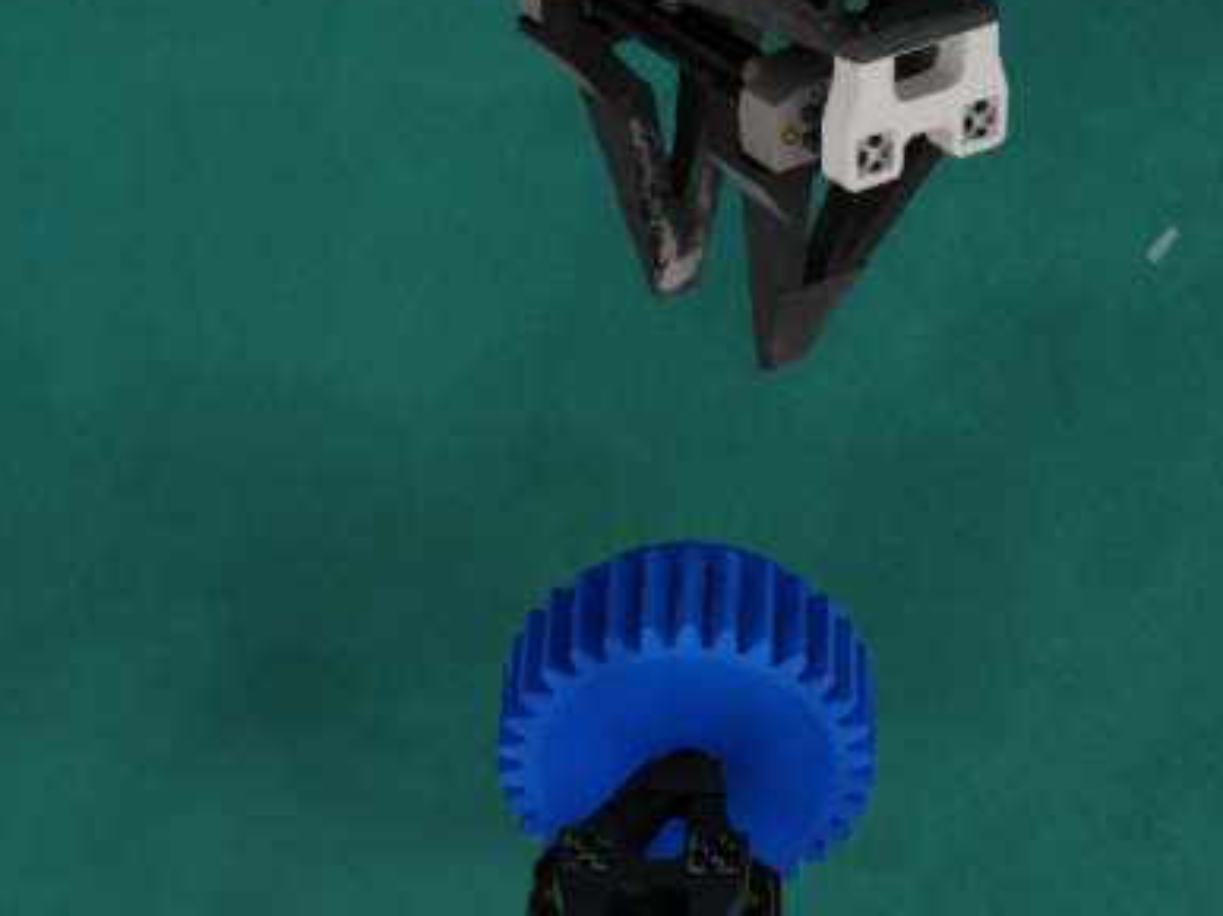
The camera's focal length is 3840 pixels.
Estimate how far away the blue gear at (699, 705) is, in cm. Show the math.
True size: about 9.7 cm
Edge pixels: (502, 682), (875, 726)
Size in the image = sqrt((875 - 502)^2 + (726 - 682)^2) = 376 px
Distance from the camera = focal length * true size / size in the image = 3840 * 9.7 / 376 = 99.1 cm
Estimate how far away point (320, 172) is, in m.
1.149
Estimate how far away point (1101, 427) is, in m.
1.146
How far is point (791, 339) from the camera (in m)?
0.938
